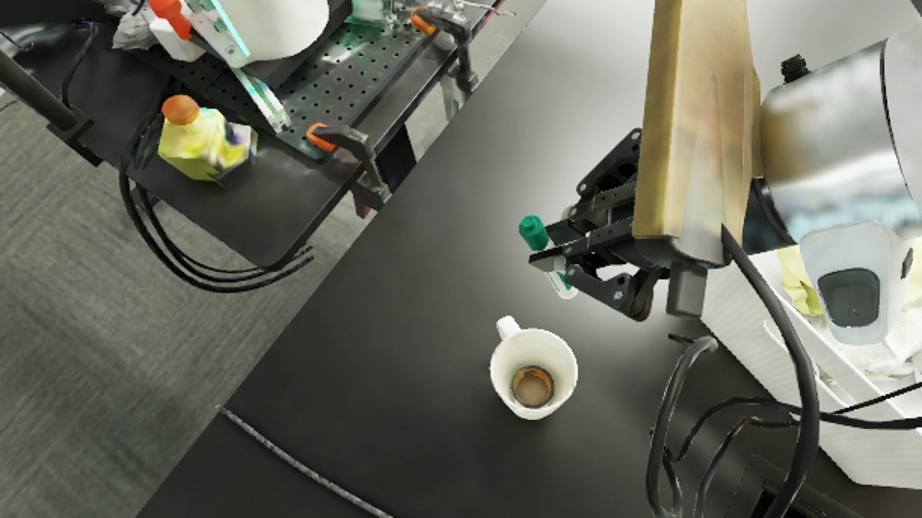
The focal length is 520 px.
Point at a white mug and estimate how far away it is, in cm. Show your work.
Location: (550, 346)
Endpoints: (514, 412), (545, 330)
Apparent size = sqrt((545 - 514)^2 + (412 - 330)^2) = 88 px
True size: about 8.6 cm
Distance from the camera = focal length * true size / apparent size = 520 * 8.6 / 88 = 50.8 cm
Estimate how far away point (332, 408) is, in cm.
61.2
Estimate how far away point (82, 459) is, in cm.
137.6
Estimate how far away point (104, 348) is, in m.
1.490
